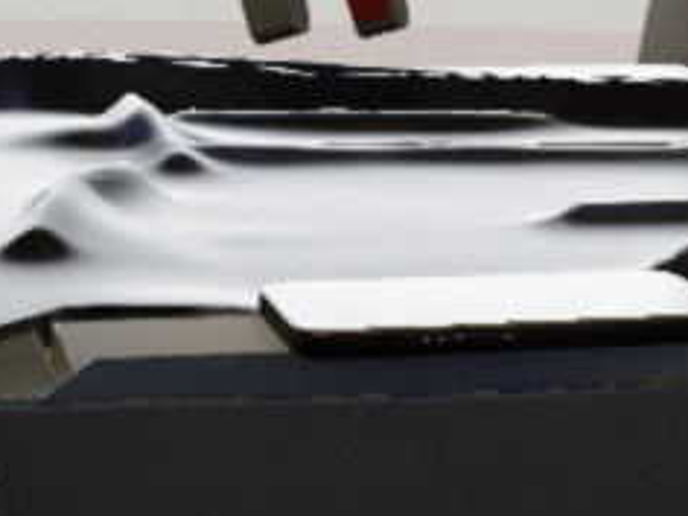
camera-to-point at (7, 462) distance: 528 millimeters.
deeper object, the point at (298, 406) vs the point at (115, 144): The point at (115, 144).
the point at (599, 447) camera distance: 567 millimeters.
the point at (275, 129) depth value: 1249 millimeters.
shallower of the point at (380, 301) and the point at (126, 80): The point at (380, 301).
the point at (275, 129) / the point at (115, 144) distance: 174 millimeters.
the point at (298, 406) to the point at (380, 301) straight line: 90 millimeters.
